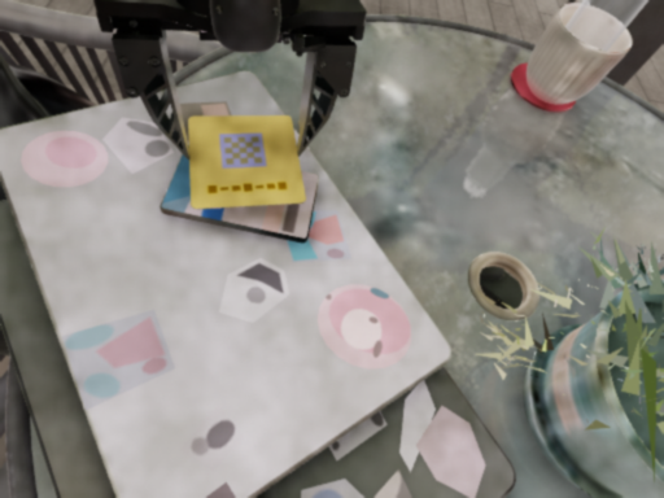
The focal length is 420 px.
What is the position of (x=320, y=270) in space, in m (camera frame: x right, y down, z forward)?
(-0.008, 0.016, 0.302)

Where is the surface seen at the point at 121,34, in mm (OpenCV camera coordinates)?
(-110, -112, 217)

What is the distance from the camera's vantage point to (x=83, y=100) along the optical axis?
21.07 inches

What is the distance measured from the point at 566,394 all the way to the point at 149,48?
0.333 m

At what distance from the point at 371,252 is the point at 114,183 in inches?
7.71

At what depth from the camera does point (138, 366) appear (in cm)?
24.8

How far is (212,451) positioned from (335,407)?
0.246 feet

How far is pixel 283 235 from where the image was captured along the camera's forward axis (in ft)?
0.995

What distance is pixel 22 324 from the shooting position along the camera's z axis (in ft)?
0.876

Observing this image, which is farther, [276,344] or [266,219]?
[266,219]

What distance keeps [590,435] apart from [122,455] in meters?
0.278

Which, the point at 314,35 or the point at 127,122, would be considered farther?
the point at 127,122

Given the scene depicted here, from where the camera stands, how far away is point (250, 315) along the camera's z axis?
276 mm

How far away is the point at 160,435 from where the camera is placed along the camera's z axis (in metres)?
0.233

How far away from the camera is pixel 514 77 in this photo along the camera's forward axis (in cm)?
53.6

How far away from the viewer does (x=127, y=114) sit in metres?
0.337

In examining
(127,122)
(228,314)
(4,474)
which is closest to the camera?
(228,314)
